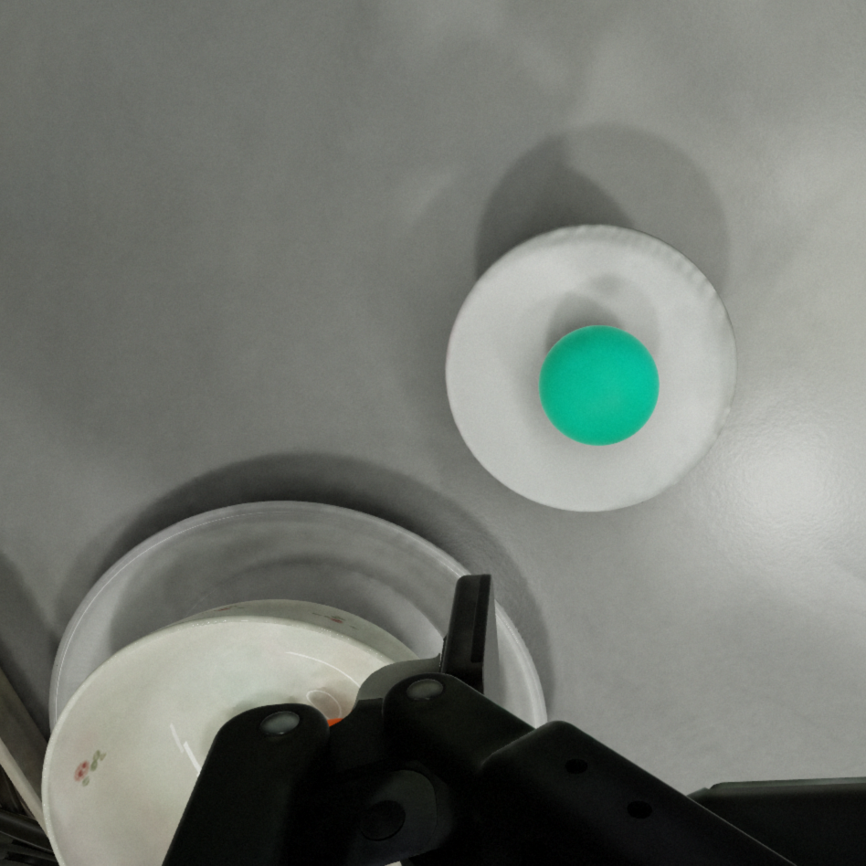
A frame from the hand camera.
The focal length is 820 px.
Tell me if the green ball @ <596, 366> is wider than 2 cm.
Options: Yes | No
Yes
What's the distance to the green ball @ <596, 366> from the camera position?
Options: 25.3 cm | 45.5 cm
25.3 cm
